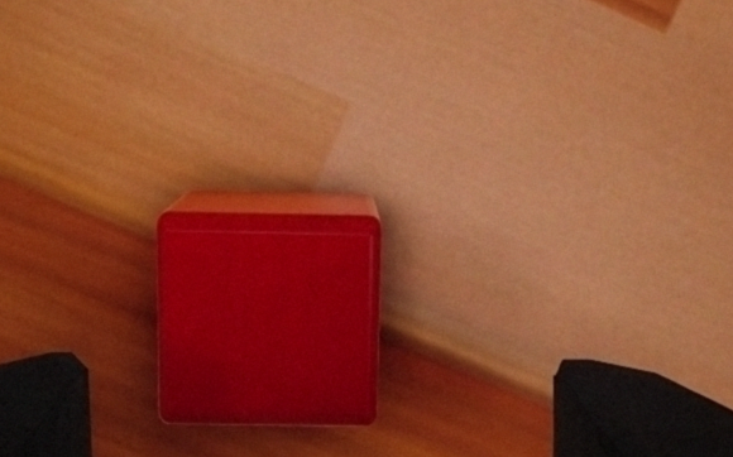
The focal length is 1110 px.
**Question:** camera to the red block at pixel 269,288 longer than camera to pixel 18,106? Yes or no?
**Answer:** no

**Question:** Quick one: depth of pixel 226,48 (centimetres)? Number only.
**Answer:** 17

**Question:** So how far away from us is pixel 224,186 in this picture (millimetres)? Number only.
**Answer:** 174

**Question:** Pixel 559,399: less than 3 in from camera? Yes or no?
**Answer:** no

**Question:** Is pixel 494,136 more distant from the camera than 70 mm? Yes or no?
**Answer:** yes

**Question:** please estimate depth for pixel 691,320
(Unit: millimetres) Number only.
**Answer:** 179

